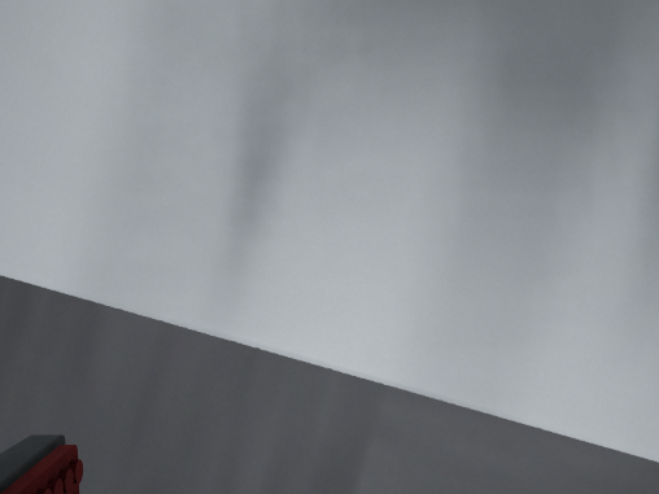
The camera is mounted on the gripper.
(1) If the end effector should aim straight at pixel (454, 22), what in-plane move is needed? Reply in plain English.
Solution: Just 0.5 inches right and 3.1 inches up.
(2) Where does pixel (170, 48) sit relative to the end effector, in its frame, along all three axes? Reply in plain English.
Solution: About 2.0 inches left, 2.9 inches up and 3.3 inches forward.
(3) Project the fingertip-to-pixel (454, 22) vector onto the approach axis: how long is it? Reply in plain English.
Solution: Around 3.3 inches forward.
